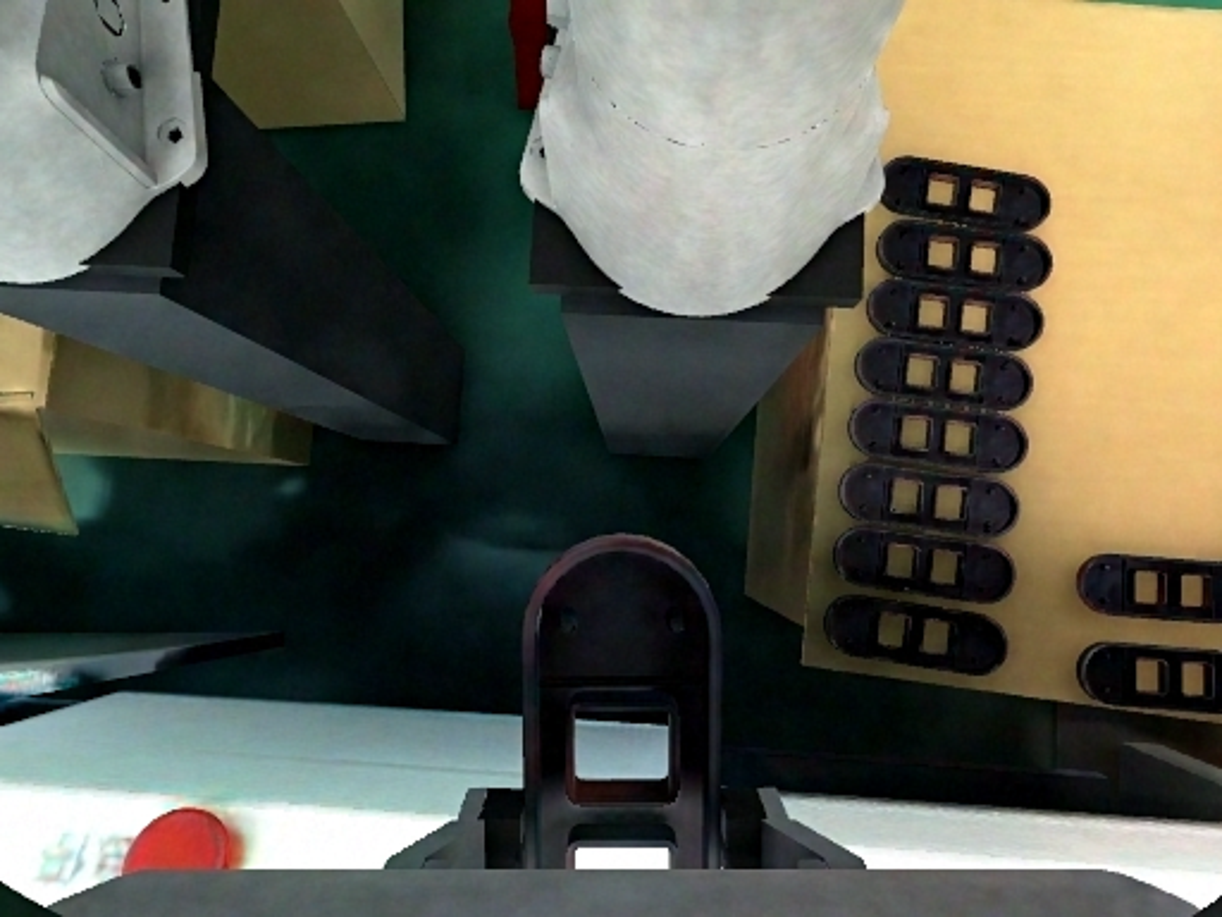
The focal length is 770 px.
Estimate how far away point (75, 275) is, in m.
0.425
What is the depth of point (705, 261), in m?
0.350
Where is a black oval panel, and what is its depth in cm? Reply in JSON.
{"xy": [896, 251], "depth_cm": 63.8}
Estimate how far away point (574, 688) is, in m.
0.193
